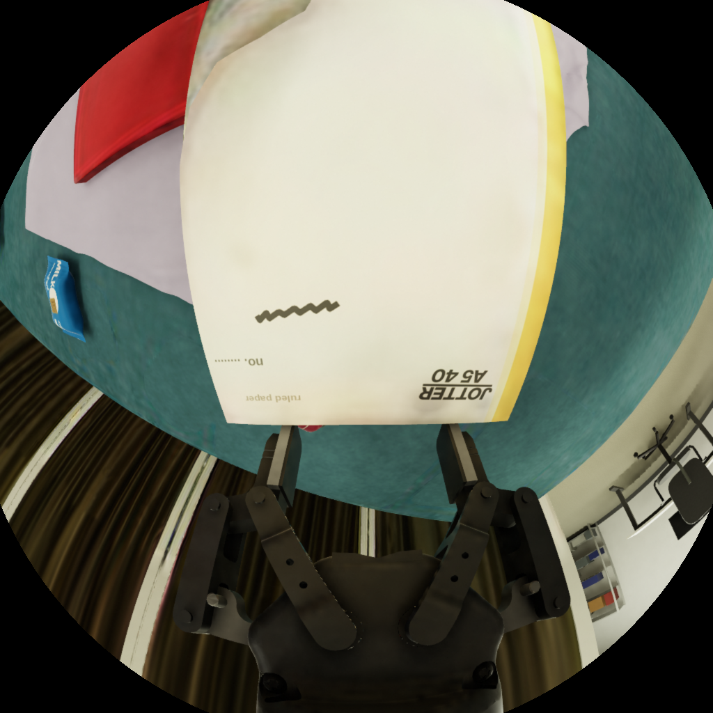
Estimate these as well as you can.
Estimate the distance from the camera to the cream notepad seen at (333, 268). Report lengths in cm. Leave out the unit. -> 8.7
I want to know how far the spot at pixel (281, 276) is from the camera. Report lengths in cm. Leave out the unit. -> 8.8
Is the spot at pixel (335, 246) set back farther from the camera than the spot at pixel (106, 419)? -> No
